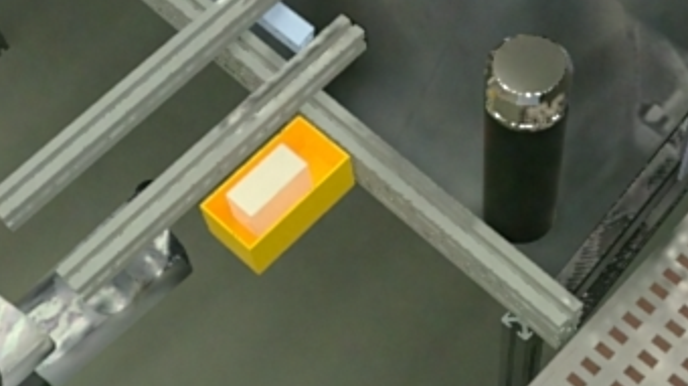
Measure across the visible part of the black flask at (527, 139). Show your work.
True size: about 6.4 cm
Edge pixels: (483, 138), (564, 140)
Apparent size = sqrt((564 - 483)^2 + (140 - 138)^2) = 81 px
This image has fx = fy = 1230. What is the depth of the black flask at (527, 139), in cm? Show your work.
Distance = focal length * true size / apparent size = 1230 * 6.4 / 81 = 97.2 cm
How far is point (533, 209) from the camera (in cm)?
106.4
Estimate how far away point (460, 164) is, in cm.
117.1
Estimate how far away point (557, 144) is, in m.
0.984
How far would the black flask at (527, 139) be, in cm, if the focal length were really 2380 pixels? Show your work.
Distance = focal length * true size / apparent size = 2380 * 6.4 / 81 = 188.0 cm
